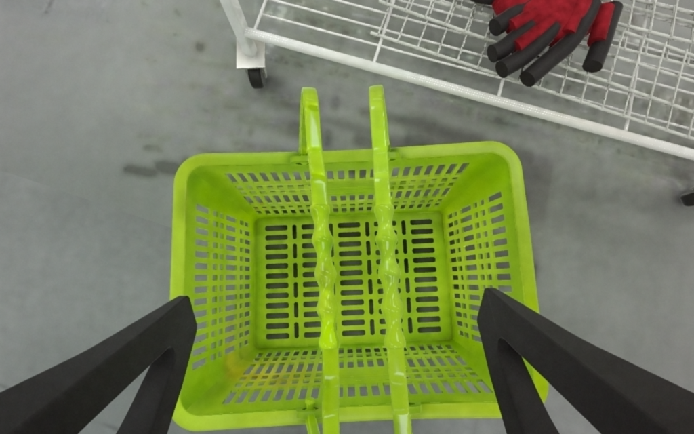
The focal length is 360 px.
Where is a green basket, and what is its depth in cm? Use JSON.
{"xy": [190, 191], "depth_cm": 36.3}
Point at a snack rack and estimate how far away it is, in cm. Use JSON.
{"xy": [254, 46], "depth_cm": 50.7}
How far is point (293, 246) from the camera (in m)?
0.530
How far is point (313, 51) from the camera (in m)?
0.462
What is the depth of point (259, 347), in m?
0.500
